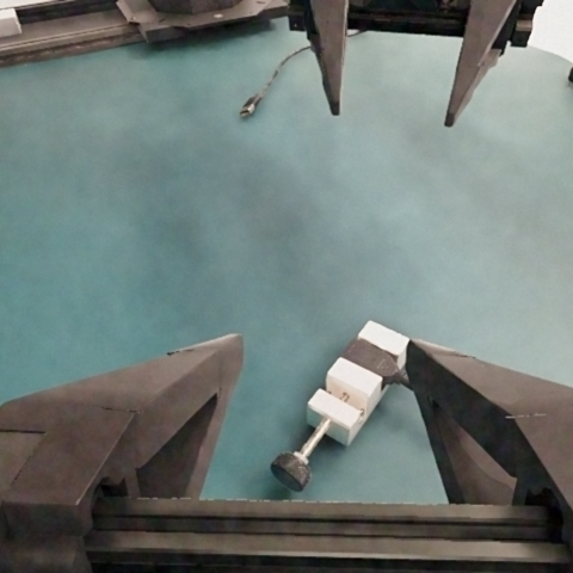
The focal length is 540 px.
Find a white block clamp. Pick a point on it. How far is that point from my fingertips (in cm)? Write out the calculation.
Where the fingertips would meet: at (324, 348), depth ≈ 16.2 cm
White block clamp: at (347, 392), depth ≈ 27.4 cm
Ahead = object depth - fingertip depth = 27.4 - 16.2 = 11.2 cm
Right of the fingertips ≈ 1.7 cm
Down from the fingertips ≈ 3.5 cm
Distance = √(ahead² + right² + down²) = √(11.2² + 1.7² + 3.5²) = 11.9 cm
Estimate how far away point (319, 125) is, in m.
0.52
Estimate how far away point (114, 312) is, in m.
0.35
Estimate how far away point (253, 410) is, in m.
0.29
